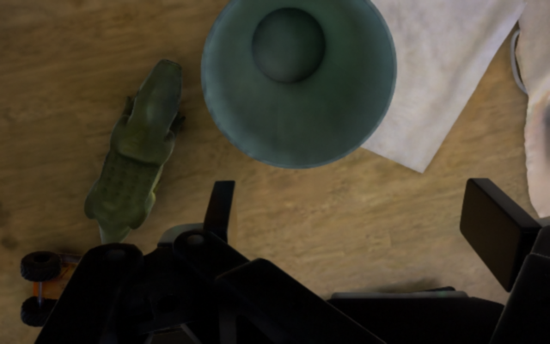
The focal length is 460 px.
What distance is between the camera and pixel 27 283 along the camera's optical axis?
382 mm

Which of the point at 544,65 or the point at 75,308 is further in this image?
the point at 544,65

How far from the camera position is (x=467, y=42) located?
33.5 centimetres

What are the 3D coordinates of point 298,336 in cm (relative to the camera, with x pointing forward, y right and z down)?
(7.8, 0.4, 2.8)

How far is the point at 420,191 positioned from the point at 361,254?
74mm

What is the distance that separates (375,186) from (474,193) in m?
0.22

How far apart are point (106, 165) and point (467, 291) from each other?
0.33 m

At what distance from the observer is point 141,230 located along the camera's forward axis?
37.2cm

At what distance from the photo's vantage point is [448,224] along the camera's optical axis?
39.3 cm

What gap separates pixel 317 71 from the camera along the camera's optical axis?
324 millimetres

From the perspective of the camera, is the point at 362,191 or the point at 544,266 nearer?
the point at 544,266

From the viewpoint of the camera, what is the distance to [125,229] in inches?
12.70

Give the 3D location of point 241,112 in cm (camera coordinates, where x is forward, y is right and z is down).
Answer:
(24.9, -1.8, -3.2)

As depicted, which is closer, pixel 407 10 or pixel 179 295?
pixel 179 295

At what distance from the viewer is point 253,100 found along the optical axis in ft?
0.90

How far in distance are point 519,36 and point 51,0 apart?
12.98 inches

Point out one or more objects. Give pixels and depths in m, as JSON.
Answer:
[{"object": "teal cup", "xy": [334, 73], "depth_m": 0.293}]

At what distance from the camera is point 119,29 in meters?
0.32
